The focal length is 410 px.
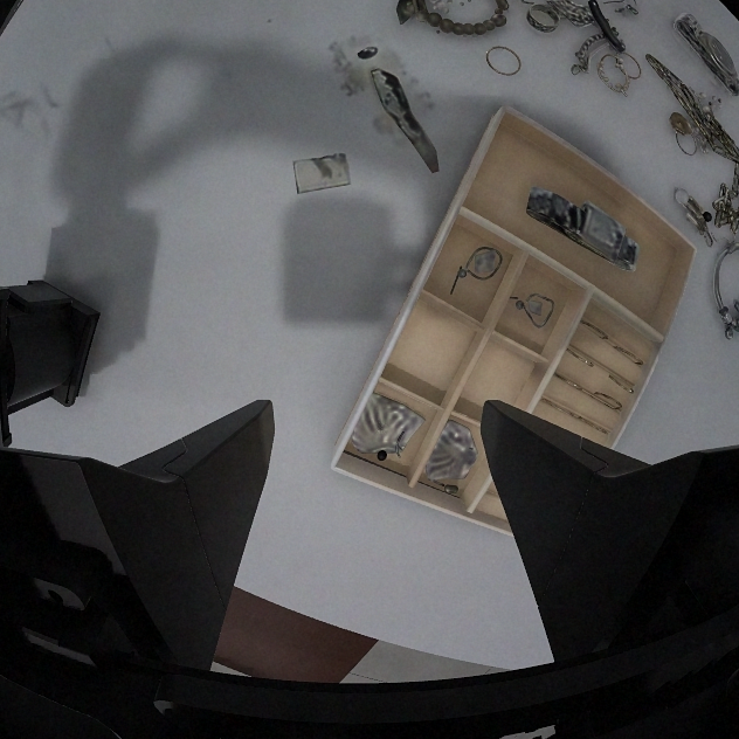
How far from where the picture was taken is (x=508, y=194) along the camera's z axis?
0.673ft

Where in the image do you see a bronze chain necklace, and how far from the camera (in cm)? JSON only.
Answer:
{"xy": [722, 208], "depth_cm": 20.7}

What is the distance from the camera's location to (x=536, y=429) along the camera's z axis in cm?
8.4

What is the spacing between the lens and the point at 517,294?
21.7cm

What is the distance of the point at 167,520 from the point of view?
54mm

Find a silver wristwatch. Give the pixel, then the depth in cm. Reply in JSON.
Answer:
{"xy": [581, 227], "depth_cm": 19.6}

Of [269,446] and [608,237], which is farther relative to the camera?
[608,237]

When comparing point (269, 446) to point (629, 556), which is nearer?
point (629, 556)

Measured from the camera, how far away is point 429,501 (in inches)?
8.64

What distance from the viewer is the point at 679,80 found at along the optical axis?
0.19m

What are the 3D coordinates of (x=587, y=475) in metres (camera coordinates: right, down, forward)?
(0.038, 0.018, 0.063)

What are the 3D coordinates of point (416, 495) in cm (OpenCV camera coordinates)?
(2.7, 7.0, 22.0)

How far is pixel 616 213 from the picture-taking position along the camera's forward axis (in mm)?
208

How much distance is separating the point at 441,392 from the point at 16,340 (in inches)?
9.19

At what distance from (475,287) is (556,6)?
215 millimetres

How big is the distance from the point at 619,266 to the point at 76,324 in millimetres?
331

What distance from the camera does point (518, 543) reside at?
8.6 cm

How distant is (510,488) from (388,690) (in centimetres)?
6.4

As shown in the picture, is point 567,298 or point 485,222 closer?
point 485,222
